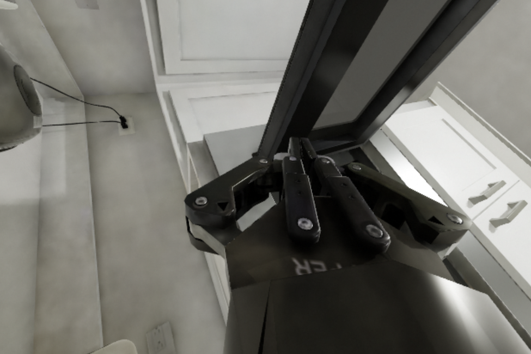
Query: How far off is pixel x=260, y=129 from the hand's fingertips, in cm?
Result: about 27.3 cm
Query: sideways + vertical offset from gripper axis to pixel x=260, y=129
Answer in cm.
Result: left by 3.7 cm, down by 8.6 cm
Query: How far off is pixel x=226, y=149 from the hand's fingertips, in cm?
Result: about 23.3 cm
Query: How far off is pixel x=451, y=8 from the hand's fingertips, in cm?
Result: about 35.0 cm
